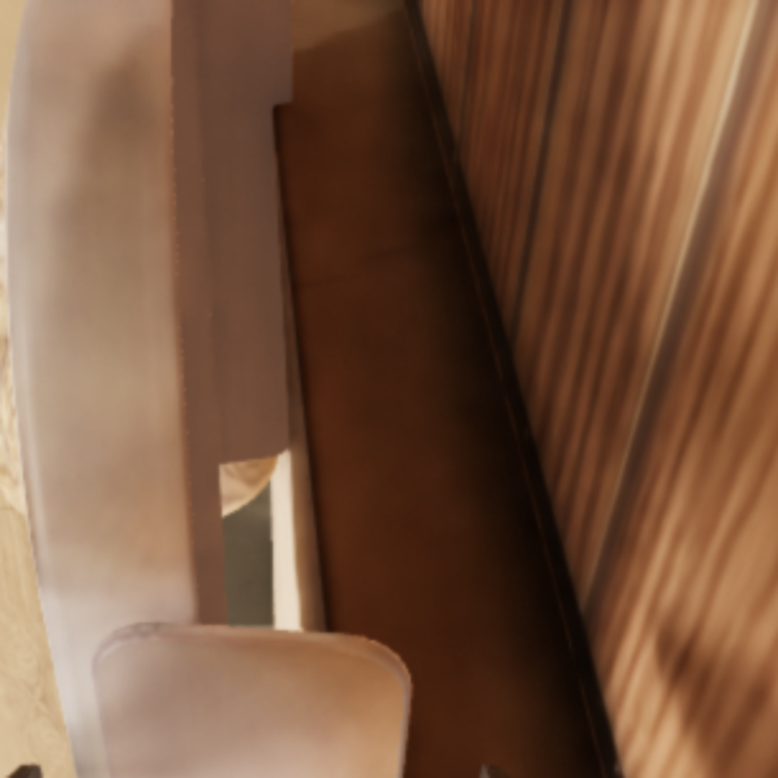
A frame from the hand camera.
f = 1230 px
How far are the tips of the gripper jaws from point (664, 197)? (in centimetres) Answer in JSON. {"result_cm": 9.0}
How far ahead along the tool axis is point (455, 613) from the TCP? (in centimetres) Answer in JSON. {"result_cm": 5.4}
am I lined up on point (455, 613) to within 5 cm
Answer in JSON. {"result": true}
